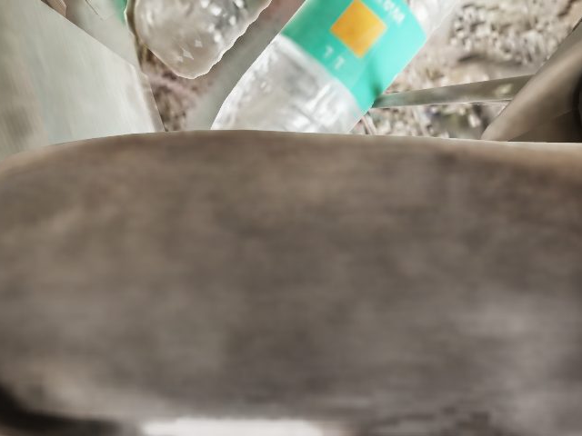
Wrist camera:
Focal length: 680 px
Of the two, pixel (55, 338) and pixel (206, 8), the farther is pixel (206, 8).
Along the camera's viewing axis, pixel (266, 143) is 6 centimeters out.
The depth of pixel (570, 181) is 6 centimeters.
